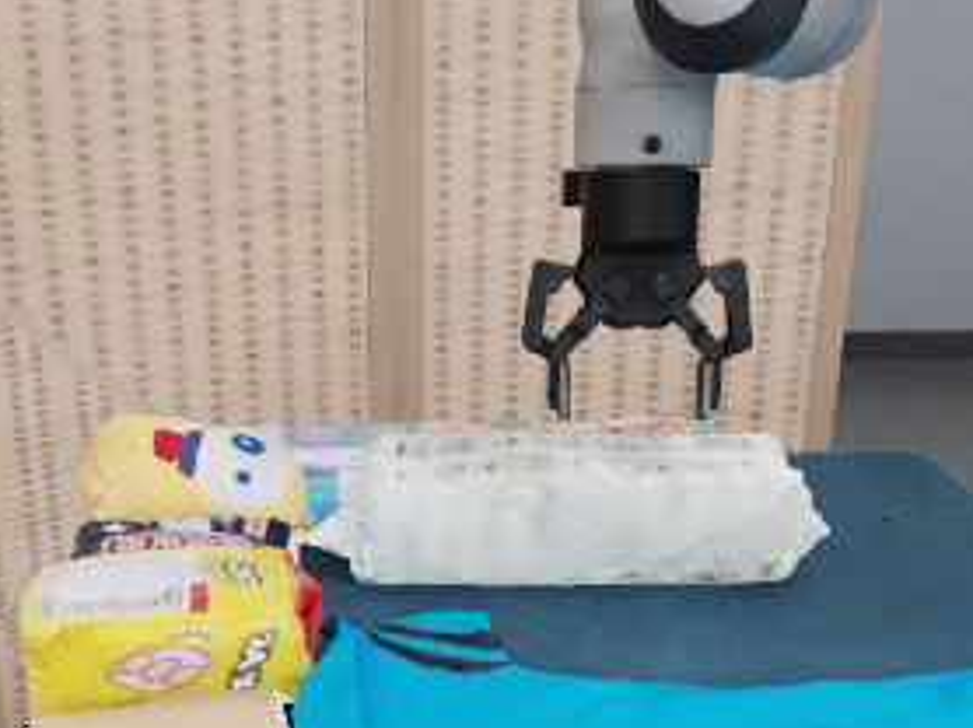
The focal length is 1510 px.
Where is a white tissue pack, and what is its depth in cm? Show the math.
Location: (544, 537)
Edges: (336, 509), (811, 509)
Size in pixels = 811 − 336 = 475 px
Real size ≈ 33.5 cm
Depth = focal length × real size / size in pixels = 1510 × 33.5 / 475 = 106.5 cm
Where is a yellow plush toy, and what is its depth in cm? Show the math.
Location: (173, 463)
Edges: (84, 462), (304, 489)
Size in pixels = √((304 − 84)² + (489 − 462)²) = 222 px
Real size ≈ 15.9 cm
Depth = focal length × real size / size in pixels = 1510 × 15.9 / 222 = 108.1 cm
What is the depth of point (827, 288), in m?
1.599
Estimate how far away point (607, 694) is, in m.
0.920
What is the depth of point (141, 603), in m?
0.906
